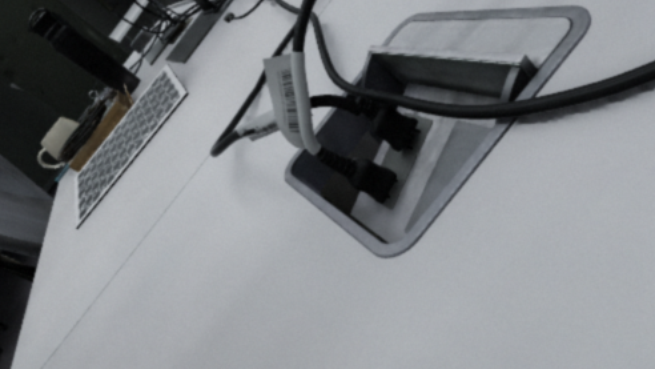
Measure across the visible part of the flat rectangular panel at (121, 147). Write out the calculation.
Actual span ≈ 30.5 cm
Edge pixels: (74, 206), (178, 78)
Span in pixels = √((178 - 74)² + (206 - 78)²) = 165 px
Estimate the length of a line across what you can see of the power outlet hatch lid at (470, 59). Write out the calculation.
Actual span ≈ 4.5 cm
Edge pixels: (469, 20), (471, 92)
Span in pixels = √((471 - 469)² + (92 - 20)²) = 72 px
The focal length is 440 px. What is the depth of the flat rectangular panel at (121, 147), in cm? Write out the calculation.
Depth = focal length × actual span / span in pixels = 440 × 30.5 / 165 = 81.3 cm
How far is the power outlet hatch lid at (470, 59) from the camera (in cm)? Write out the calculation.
Depth = focal length × actual span / span in pixels = 440 × 4.5 / 72 = 27.5 cm
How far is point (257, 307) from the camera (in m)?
0.27
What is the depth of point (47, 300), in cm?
65.0
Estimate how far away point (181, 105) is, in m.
0.72
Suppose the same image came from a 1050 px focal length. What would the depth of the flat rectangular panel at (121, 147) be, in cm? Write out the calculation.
Depth = focal length × actual span / span in pixels = 1050 × 30.5 / 165 = 194.1 cm
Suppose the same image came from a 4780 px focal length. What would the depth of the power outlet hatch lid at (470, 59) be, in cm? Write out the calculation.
Depth = focal length × actual span / span in pixels = 4780 × 4.5 / 72 = 298.8 cm
